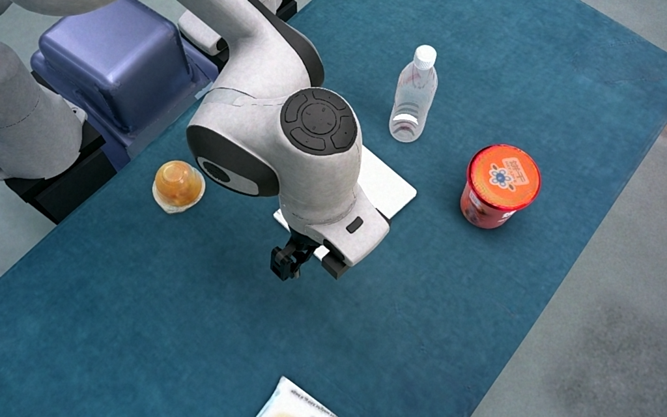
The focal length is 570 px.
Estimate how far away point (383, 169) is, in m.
1.023
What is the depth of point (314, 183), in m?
0.532
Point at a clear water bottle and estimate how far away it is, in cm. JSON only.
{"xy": [416, 92], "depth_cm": 91.5}
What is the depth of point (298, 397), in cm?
85.9
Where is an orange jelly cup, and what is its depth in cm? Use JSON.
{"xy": [178, 190], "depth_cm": 95.7}
